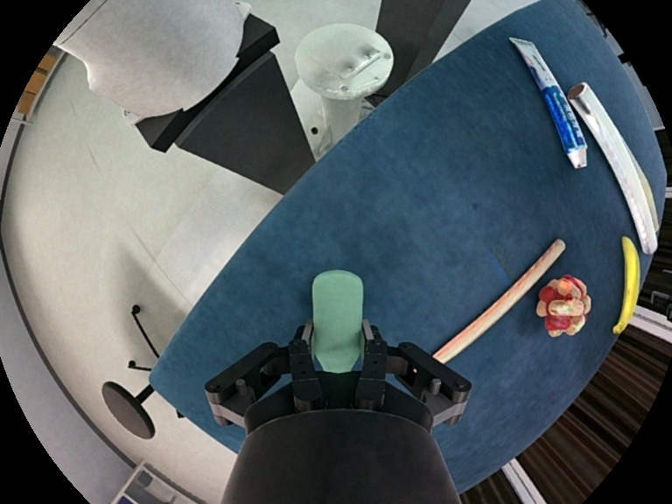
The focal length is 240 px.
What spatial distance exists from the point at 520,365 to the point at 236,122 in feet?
1.542

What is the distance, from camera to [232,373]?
0.109 m

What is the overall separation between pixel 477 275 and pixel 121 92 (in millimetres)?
374

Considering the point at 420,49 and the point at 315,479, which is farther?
the point at 420,49

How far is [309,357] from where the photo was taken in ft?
0.400

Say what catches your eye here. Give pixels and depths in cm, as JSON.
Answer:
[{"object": "wooden drumstick", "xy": [446, 351], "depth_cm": 20.8}, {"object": "stool", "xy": [126, 416], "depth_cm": 58.5}, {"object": "light green brush", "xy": [340, 322], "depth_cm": 17.1}]

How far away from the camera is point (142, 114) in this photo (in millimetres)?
160

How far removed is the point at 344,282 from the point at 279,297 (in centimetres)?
7.7

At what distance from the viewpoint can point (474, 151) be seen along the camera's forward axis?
196mm

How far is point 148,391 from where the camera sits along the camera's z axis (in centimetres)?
77.1

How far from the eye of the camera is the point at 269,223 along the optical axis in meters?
0.206

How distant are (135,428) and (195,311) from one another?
1.089 m

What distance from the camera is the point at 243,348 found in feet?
0.729

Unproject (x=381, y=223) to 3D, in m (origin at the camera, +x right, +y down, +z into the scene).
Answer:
(0.039, -0.025, 0.206)

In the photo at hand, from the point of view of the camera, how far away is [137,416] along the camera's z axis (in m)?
0.578

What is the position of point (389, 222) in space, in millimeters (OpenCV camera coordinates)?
(47, -25, 206)

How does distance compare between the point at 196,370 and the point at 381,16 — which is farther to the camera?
the point at 381,16

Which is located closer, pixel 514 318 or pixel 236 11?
pixel 236 11
